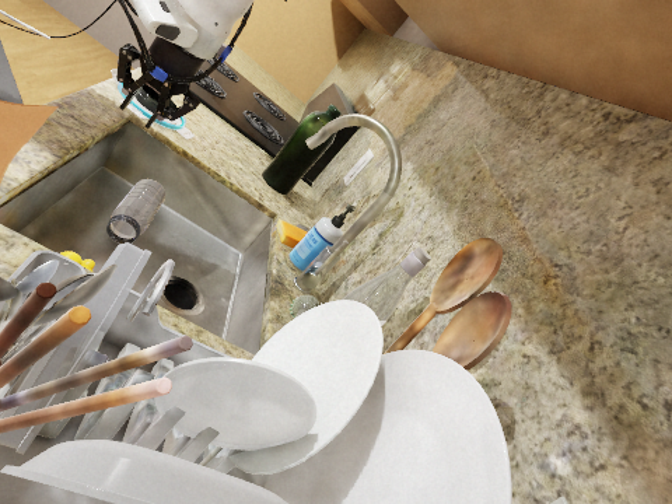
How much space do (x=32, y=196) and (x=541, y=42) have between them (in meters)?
0.77

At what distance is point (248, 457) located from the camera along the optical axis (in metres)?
0.38

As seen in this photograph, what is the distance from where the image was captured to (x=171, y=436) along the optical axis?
40.9 cm

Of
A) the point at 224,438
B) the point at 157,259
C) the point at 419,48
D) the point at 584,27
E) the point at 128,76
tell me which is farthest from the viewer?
the point at 419,48

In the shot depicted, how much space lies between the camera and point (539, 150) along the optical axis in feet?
1.97

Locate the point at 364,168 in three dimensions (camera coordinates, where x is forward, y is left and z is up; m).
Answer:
(1.152, -0.080, 0.229)

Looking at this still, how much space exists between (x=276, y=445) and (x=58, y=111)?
0.70 m

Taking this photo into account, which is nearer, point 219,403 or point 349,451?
point 219,403

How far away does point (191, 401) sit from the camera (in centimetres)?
34.5

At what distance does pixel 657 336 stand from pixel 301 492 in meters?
0.34

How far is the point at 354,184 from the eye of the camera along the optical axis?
45.09 inches

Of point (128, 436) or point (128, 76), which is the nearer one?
point (128, 436)

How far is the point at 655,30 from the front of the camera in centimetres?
36.0

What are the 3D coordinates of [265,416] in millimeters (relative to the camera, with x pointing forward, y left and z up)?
(355, 59, -139)

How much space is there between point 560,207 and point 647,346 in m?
0.21

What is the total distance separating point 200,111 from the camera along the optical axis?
1.26 metres

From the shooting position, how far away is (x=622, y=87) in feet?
1.64
